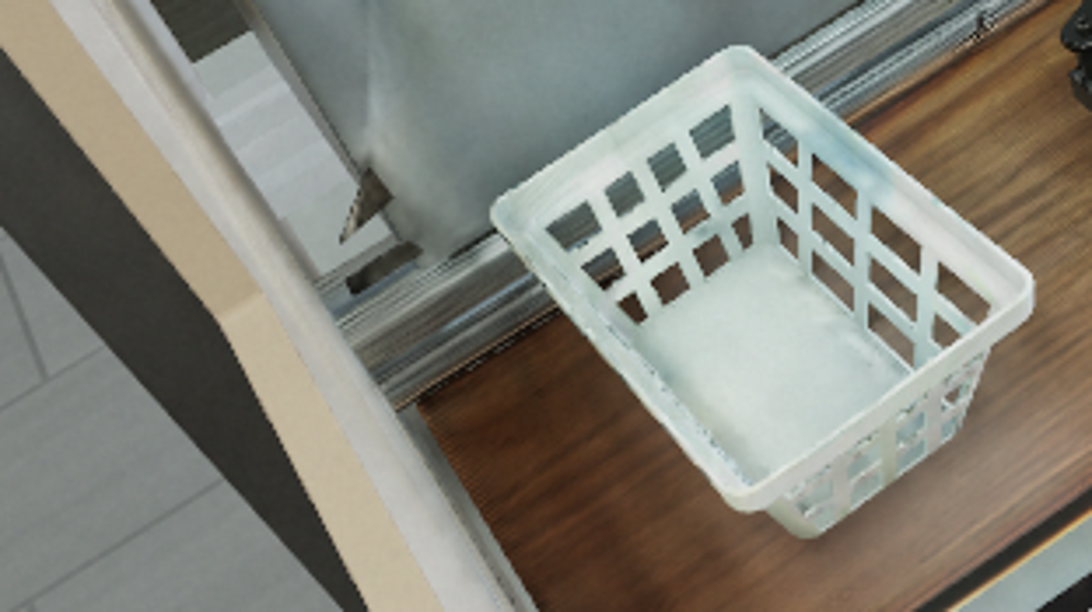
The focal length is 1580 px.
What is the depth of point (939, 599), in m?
0.440
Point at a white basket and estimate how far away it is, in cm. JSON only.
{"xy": [803, 417], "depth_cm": 48.5}
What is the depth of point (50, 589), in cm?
169.9
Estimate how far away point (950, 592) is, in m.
0.441
